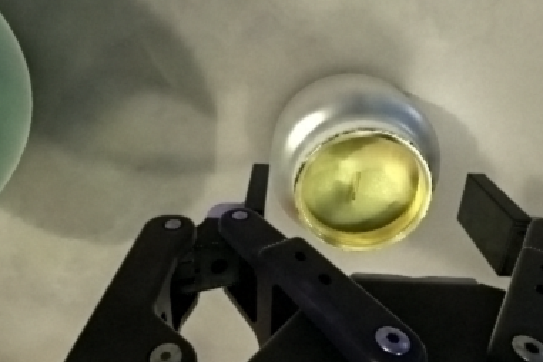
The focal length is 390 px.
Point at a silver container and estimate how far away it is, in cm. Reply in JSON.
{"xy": [358, 160], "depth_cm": 17.3}
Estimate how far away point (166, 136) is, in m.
0.221
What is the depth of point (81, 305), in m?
0.270
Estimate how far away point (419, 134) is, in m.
0.171
